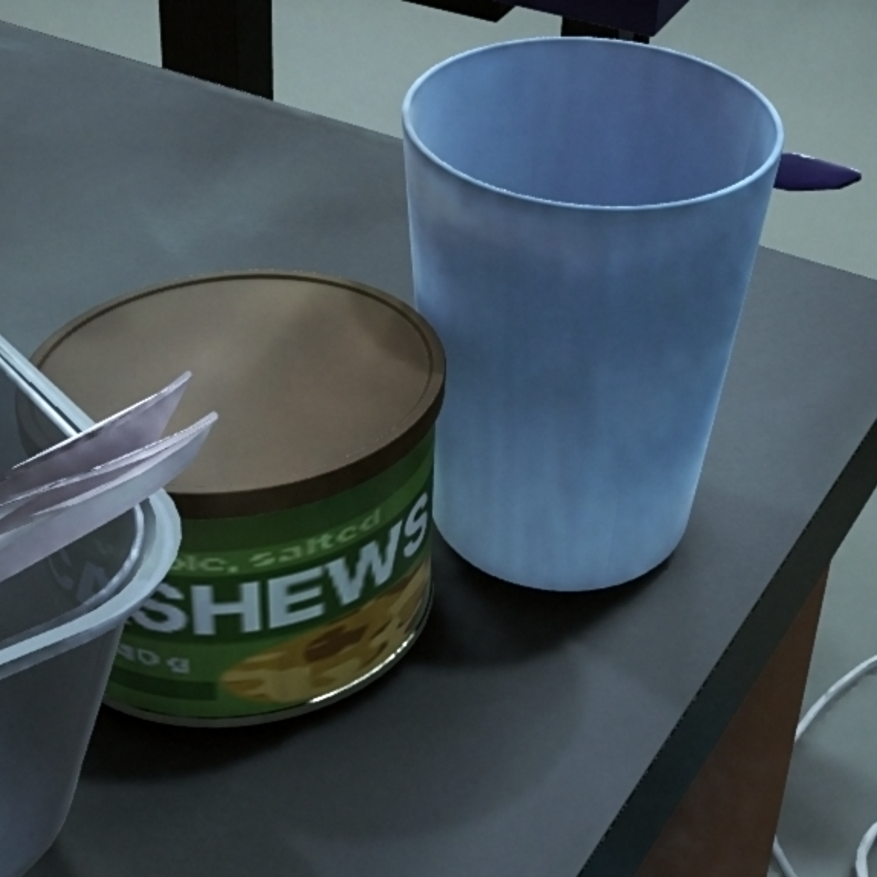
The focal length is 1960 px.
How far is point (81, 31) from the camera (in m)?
2.80
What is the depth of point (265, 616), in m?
0.44
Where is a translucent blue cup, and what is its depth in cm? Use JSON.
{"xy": [625, 211], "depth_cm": 42.7}
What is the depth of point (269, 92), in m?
1.38
